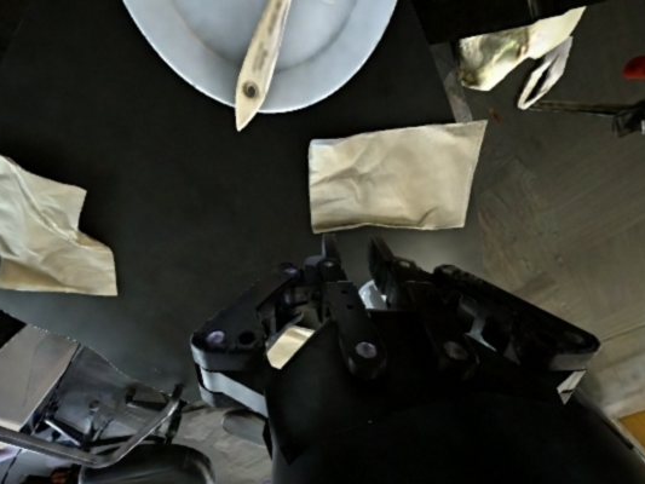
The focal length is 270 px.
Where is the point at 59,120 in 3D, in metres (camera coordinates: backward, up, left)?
(-0.209, 0.099, 0.215)

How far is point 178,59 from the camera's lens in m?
0.188

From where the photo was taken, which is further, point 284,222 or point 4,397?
point 4,397

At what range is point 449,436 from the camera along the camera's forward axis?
4.0 centimetres

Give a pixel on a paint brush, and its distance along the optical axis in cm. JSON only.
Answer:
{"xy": [258, 55], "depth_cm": 18.2}

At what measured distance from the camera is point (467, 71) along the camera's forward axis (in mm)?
793

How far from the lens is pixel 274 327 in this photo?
0.112m

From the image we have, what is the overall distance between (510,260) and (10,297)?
160.8 cm

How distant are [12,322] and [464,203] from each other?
5.026ft

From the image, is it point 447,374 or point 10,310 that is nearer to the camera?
point 447,374

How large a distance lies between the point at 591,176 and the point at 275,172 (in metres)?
1.420

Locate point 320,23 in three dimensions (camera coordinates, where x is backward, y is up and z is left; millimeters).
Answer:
(-195, 159, 3)

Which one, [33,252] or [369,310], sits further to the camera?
[33,252]

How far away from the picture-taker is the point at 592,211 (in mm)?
1214

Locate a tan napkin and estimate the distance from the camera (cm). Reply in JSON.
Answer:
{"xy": [376, 166], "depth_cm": 25.8}

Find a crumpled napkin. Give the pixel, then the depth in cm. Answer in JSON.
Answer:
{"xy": [74, 263], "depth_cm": 27.4}

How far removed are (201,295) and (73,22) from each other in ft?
0.860

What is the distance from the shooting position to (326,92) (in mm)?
210

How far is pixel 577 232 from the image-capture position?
1.270 m

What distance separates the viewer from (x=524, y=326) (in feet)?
0.319
